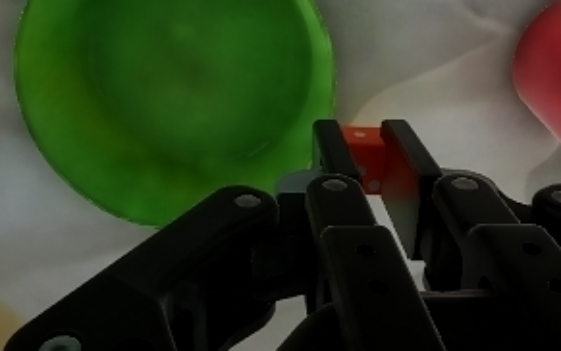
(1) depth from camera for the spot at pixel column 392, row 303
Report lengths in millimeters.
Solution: 87
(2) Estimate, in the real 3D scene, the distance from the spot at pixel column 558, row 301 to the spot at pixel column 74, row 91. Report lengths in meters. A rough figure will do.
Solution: 0.22
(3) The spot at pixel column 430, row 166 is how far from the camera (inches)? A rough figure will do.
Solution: 6
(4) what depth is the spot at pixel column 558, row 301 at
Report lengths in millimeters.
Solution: 89
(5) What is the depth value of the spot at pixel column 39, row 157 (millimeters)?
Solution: 270
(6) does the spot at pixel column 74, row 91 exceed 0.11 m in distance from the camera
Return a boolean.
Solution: True
